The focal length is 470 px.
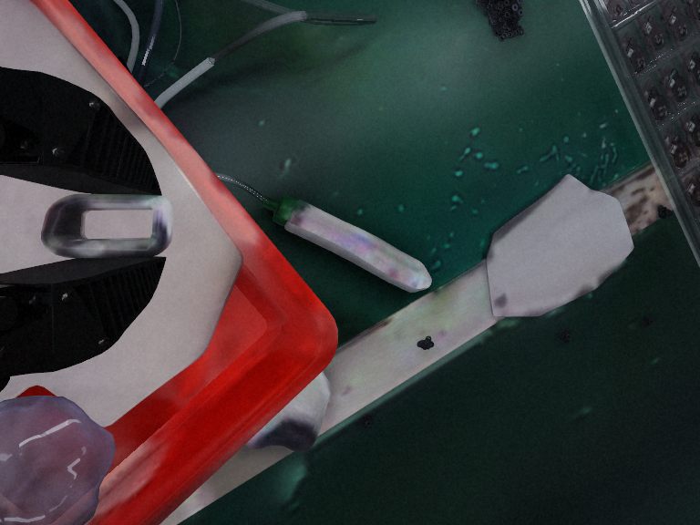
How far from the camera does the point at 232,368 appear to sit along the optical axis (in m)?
0.271

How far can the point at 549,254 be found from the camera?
15.37 inches

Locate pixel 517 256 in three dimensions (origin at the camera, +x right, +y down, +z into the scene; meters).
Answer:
(0.138, -0.005, 0.385)

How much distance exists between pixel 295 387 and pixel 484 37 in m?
0.305

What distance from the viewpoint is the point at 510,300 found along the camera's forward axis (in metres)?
0.387

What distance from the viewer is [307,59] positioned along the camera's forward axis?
0.337 metres

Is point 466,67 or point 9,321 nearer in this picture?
point 9,321

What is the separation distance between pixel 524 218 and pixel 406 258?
115mm

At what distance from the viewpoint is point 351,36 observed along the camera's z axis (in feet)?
1.127

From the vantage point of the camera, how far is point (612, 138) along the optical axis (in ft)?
1.335

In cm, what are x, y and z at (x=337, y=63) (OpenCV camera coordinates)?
(-0.9, -14.7, 34.3)

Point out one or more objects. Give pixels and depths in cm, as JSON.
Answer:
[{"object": "white rounded cylinder", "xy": [386, 269], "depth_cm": 33.5}, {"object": "thin curved tube", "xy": [313, 17], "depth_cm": 27.5}, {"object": "hollow rounded rectangular ring", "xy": [71, 231], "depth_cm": 16.6}, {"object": "white folded cloth", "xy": [584, 252], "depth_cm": 39.9}]

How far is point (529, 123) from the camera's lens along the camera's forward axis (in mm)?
386

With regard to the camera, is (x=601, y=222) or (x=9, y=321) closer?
(x=9, y=321)

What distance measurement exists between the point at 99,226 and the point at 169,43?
0.524ft

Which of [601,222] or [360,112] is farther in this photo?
[601,222]

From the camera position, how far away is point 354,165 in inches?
13.85

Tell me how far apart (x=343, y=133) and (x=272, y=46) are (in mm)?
78
